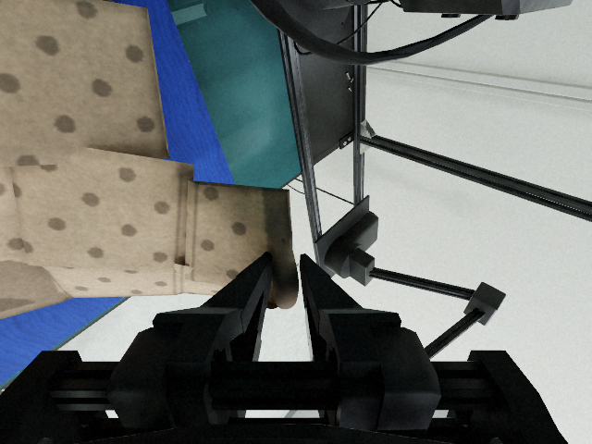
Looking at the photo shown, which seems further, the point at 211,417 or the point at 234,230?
the point at 234,230

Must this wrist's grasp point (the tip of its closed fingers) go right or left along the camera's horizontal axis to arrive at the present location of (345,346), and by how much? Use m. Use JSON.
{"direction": "right", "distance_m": 0.022}

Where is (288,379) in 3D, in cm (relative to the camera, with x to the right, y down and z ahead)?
(-0.2, 4.8, 8.7)

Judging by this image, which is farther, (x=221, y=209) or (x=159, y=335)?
(x=221, y=209)

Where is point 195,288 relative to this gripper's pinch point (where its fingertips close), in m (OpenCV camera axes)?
(-0.068, 0.021, 0.047)

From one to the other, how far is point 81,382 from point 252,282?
0.223ft

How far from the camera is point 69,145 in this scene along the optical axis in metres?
0.146

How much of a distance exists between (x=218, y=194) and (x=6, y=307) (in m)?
0.164

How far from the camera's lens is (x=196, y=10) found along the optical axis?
33.1cm

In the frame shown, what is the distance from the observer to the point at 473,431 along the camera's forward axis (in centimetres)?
9.4

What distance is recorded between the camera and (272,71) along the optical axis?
437 millimetres

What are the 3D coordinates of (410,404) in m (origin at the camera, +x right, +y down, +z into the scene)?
(0.031, 0.050, 0.079)

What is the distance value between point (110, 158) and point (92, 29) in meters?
0.063

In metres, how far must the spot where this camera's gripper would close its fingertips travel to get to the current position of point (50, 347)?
0.288

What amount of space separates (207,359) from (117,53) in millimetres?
158

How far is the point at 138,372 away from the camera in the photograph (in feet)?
0.264

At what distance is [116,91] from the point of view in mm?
152

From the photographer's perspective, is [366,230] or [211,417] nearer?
[211,417]

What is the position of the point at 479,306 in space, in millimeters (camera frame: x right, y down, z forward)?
(393, 181, 618)

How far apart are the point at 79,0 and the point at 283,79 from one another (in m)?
0.349

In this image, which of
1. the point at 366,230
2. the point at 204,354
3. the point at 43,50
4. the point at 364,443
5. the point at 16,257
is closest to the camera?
the point at 364,443

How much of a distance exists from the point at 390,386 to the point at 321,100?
0.536 meters

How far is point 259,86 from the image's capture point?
43.3 cm

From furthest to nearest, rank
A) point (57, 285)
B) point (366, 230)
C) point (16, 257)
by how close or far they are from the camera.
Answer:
point (366, 230)
point (57, 285)
point (16, 257)

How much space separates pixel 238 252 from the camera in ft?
0.586

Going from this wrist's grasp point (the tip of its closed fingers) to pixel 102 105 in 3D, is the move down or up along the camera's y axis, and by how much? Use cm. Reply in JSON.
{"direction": "up", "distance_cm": 8.9}

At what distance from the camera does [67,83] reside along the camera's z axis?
0.142 metres
